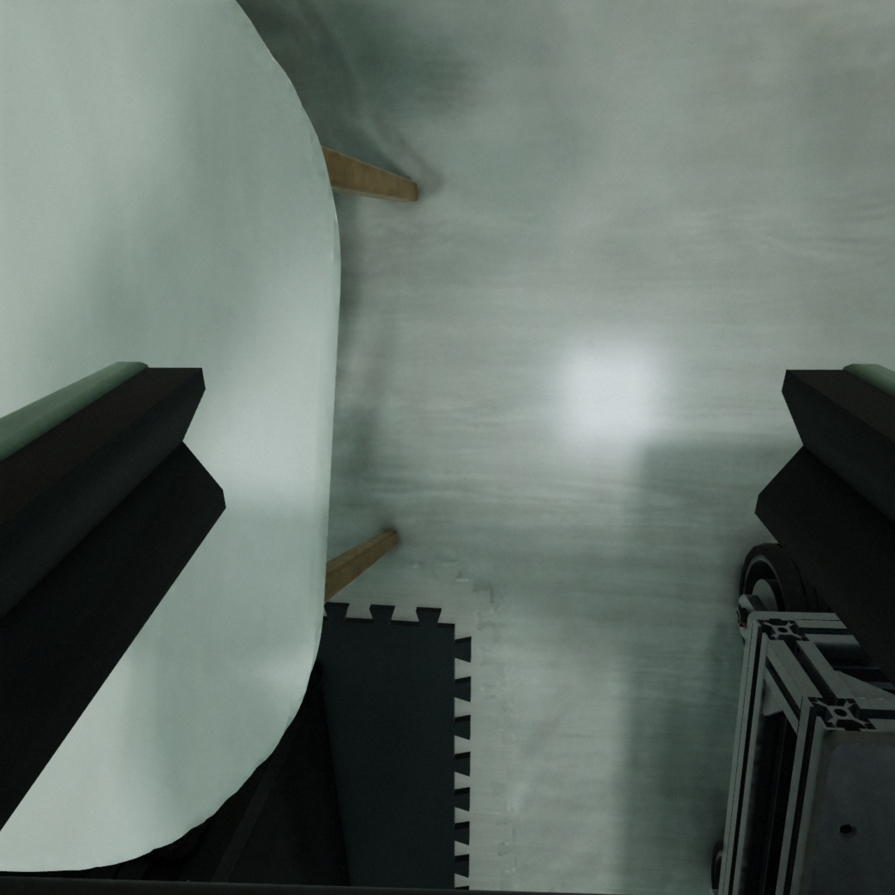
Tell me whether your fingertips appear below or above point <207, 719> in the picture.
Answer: above
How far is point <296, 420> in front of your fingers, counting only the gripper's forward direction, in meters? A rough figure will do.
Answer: 0.17
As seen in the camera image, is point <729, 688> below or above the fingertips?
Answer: below
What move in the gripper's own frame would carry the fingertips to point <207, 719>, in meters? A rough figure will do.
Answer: 0.13 left, 0.21 down, 0.13 forward
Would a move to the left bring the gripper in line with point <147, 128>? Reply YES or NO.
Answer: YES
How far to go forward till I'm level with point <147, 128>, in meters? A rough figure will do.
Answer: 0.19
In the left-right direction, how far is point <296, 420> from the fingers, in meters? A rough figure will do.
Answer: 0.08 left
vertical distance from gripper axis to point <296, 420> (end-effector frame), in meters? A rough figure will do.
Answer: 0.07 down
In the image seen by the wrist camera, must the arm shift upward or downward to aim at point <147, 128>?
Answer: up
